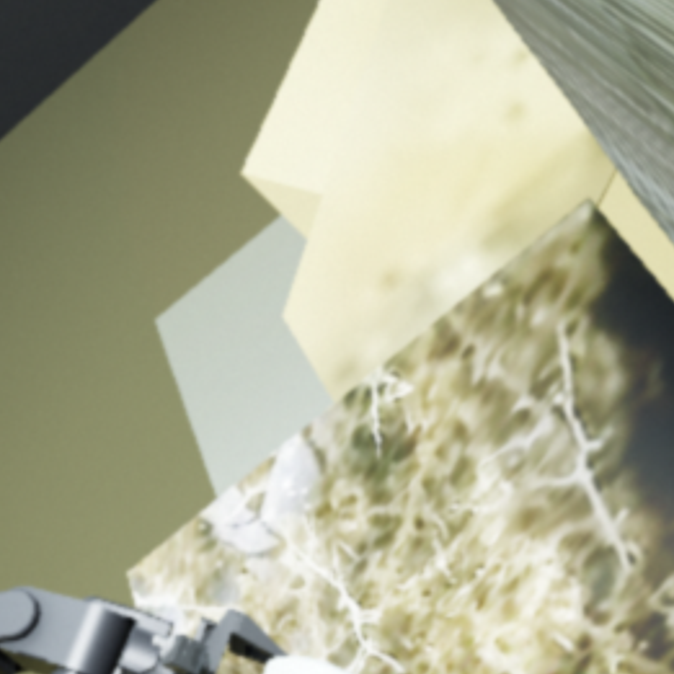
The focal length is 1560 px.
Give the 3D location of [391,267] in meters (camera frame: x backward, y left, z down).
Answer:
(-2.014, -0.069, -0.088)

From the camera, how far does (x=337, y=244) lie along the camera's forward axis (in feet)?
6.925

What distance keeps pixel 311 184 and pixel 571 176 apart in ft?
1.495

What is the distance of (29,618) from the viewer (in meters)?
1.258

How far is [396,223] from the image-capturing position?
2.059 m

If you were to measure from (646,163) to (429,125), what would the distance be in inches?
40.23

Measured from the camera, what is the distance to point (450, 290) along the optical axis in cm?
192.3

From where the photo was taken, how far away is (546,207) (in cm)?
190.7

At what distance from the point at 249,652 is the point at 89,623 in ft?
0.470

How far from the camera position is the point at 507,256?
1.897 m

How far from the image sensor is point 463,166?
2045mm

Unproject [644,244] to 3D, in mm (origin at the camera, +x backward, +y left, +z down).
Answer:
(-2003, -387, -116)

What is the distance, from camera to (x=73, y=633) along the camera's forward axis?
125.3cm

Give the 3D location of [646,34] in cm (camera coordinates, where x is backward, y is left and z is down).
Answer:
(-79.2, -15.3, -14.9)

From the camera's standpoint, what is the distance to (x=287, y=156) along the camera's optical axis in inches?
91.01
